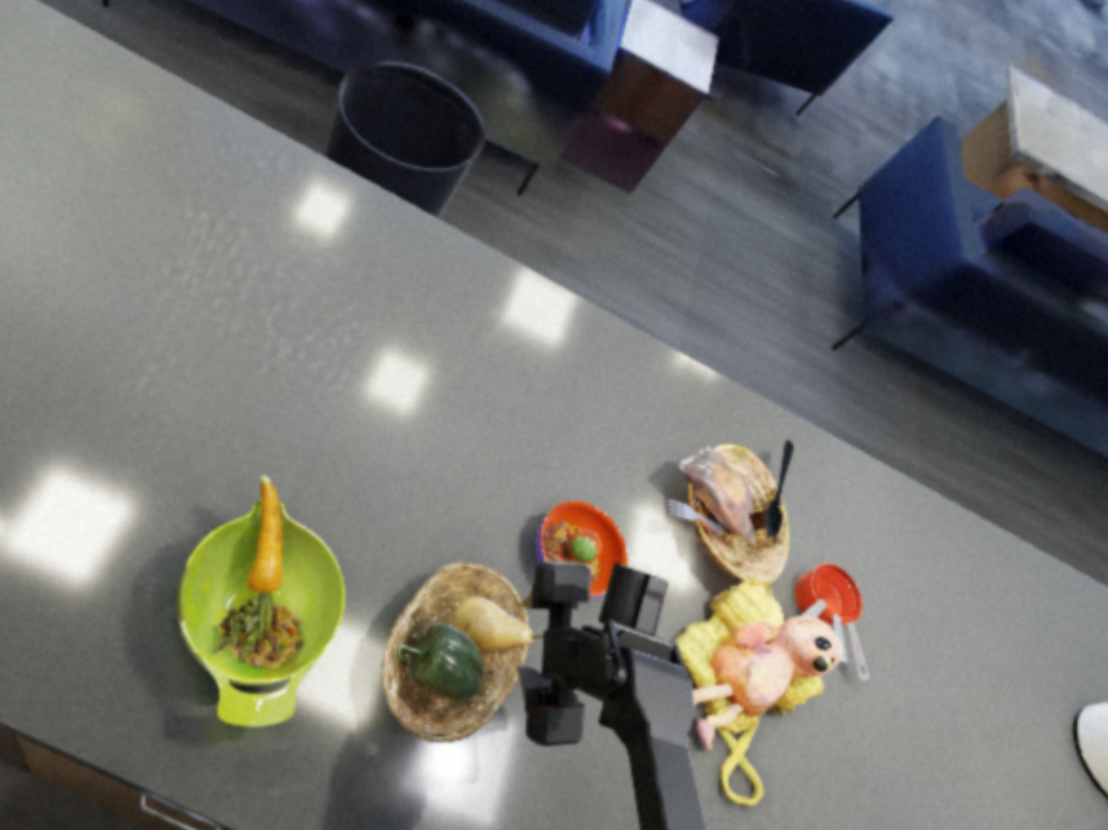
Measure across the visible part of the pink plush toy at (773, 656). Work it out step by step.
True size ≈ 19.6 cm
Opposite edges: (704, 701), (825, 623)
Apparent size = √((825 − 704)² + (701 − 623)²) = 144 px
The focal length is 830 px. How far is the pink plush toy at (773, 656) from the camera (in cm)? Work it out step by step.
Depth = focal length × true size / apparent size = 830 × 19.6 / 144 = 113.0 cm
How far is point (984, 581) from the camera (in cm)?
147.0
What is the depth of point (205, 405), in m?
1.125
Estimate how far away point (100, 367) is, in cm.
110.2
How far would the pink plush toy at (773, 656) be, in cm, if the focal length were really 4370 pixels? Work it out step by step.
Depth = focal length × true size / apparent size = 4370 × 19.6 / 144 = 594.8 cm
